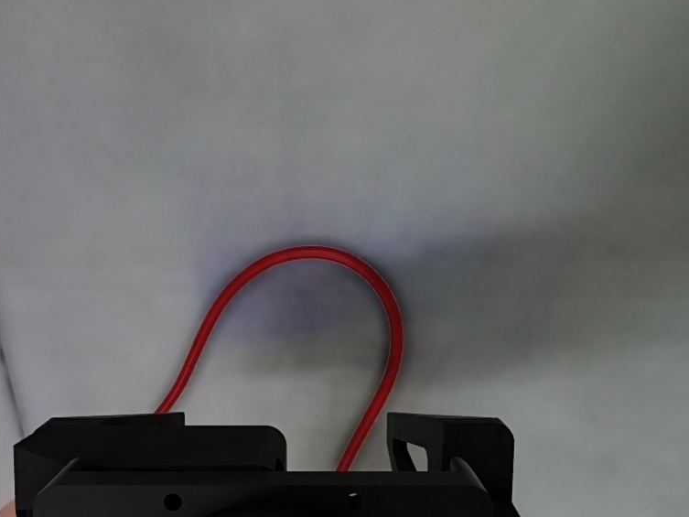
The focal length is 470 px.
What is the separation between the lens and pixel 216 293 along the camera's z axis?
1.018 feet

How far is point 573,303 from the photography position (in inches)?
11.31

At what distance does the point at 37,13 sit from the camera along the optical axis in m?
0.280

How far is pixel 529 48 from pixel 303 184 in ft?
0.464

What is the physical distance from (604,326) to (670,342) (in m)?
0.037

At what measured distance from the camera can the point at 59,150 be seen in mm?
299

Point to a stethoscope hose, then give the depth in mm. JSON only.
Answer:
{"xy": [349, 456], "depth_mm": 318}

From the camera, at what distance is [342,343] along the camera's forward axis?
0.309 m

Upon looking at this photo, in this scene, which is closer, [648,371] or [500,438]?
[500,438]

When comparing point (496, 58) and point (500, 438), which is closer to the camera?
point (500, 438)

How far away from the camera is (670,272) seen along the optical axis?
278 mm

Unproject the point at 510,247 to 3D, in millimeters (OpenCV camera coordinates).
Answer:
(95, -6, 284)

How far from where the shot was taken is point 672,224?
10.71 inches

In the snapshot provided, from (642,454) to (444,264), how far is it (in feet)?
0.563

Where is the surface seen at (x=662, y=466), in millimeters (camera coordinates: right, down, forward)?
(195, 129, 305)

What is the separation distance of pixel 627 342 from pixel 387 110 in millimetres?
195

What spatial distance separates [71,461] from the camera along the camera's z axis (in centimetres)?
10.9

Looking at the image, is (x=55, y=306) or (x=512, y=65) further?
(x=55, y=306)
